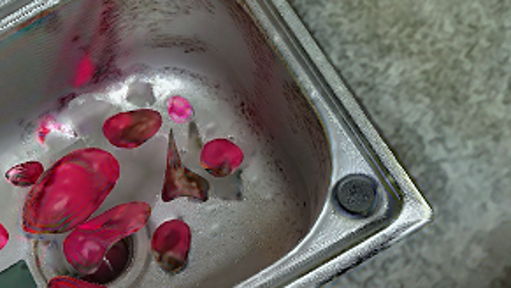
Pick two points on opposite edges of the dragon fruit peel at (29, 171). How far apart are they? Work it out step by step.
Real size ~ 3.5 cm
Endpoints: (9, 182), (41, 166)
Size in the image = sqrt((41 - 9)**2 + (182 - 166)**2) = 36 px
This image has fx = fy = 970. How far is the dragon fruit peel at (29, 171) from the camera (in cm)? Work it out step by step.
Depth = focal length * real size / size in the image = 970 * 3.5 / 36 = 94.3 cm
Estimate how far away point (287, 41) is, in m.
0.780
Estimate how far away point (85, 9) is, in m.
0.840
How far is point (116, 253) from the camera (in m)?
0.971
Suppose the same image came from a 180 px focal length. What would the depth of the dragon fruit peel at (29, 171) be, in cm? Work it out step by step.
Depth = focal length * real size / size in the image = 180 * 3.5 / 36 = 17.5 cm
